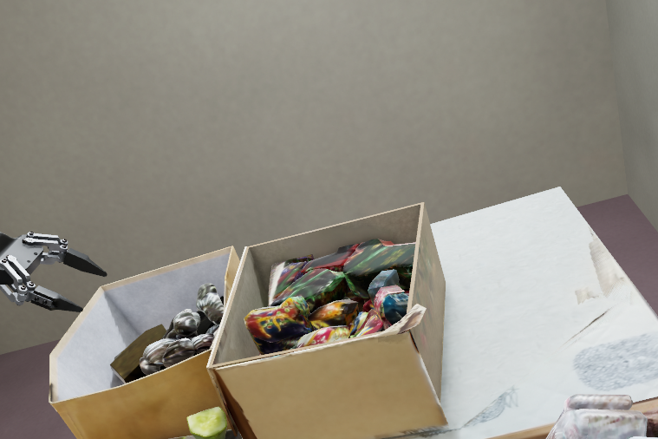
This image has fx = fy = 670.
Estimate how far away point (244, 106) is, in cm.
257.5
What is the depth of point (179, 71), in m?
2.527
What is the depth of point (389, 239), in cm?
104.1
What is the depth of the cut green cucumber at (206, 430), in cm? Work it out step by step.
Actual span ≈ 4.4 cm
Edges: (192, 435), (227, 423)
Span in the image = √((227 − 192)² + (435 − 423)²) = 37 px
Depth = focal length × actual span ÷ span in the image = 670 × 4.4 ÷ 37 = 79.7 cm
